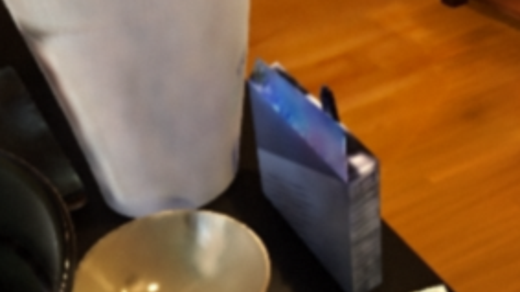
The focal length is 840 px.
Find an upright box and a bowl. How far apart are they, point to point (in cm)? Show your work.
Upright box: at (316, 151), depth ≈ 68.1 cm
Bowl: at (195, 254), depth ≈ 76.6 cm
Offset in the image plane ≈ 13.5 cm
Depth offset = 76.6 - 68.1 = 8.5 cm
Total distance = √(offset in the image plane² + depth offset²) = √(13.5² + 8.5²) = 16.0 cm
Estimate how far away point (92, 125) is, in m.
0.77
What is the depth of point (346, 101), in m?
2.30
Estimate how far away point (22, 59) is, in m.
1.13
